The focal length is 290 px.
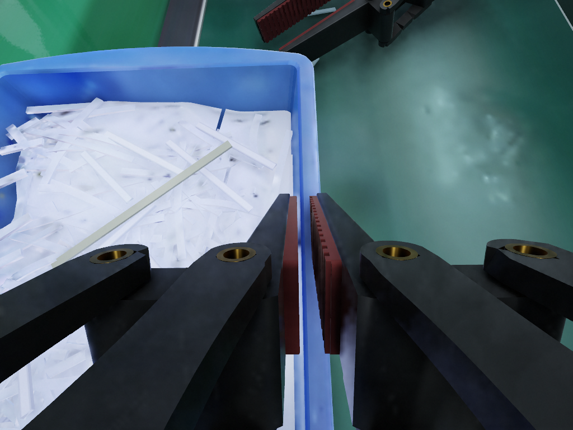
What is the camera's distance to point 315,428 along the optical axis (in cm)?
8.9

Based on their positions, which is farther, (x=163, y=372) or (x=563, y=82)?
(x=563, y=82)

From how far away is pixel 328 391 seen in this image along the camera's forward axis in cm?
9.3

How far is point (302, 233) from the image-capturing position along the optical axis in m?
0.115

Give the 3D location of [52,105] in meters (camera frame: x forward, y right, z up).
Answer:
(0.173, -0.141, 0.066)

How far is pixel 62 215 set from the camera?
15.3cm

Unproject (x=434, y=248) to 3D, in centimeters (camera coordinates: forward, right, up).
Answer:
(19.1, 9.9, -2.2)

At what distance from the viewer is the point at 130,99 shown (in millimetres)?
175

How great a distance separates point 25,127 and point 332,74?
226 mm

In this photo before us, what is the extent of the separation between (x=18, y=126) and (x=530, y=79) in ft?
1.252

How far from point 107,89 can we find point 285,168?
0.378 feet

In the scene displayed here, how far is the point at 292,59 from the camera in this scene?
15.5cm

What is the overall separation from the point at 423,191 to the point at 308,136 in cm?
11.8

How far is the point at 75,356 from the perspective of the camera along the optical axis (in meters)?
0.130

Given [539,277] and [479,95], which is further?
[479,95]

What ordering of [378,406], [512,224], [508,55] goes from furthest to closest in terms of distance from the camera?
1. [508,55]
2. [512,224]
3. [378,406]

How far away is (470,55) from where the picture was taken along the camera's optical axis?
10.31 inches
